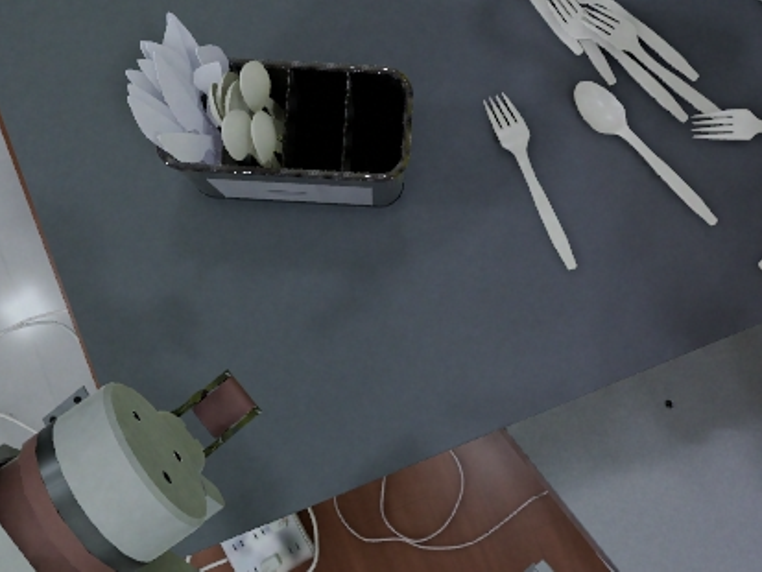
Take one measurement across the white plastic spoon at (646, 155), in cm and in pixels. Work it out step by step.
True size ≈ 16.8 cm
Edge pixels: (577, 86), (713, 223)
Size in the image = √((713 - 577)² + (223 - 86)²) = 193 px
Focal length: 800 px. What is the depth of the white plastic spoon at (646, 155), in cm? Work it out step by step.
Distance = focal length · true size / size in the image = 800 · 16.8 / 193 = 69.6 cm
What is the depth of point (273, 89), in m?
0.65
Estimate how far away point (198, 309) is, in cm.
70.0
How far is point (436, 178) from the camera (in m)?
0.71
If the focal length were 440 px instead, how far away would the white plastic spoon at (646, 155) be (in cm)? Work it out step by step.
Distance = focal length · true size / size in the image = 440 · 16.8 / 193 = 38.3 cm
